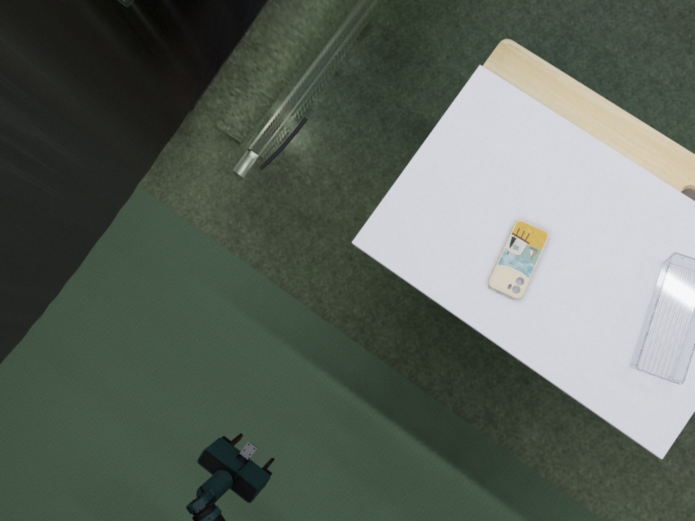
What's the straight distance from the phone case at (522, 249) over to the surface at (234, 481)? Round it.
It comes to 0.8 m.
What's the straight distance from the surface at (512, 263) over to the surface at (220, 490)? Round it.
It comes to 0.8 m.
What's the straight distance from the surface at (205, 486) over to the surface at (225, 460)? Round it.
It comes to 0.1 m.
What's the straight distance from the surface at (516, 229) over to the surface at (497, 273)? Round it.
It comes to 0.1 m.
Estimate the distance from the camera to the phone case at (522, 249). Round it.
Roughly 1.8 m.
Depth to the surface at (220, 490), please. Round it.
Somewhere near 1.8 m.
the depth at the surface at (497, 273)? Round it.
Depth: 1.8 m.
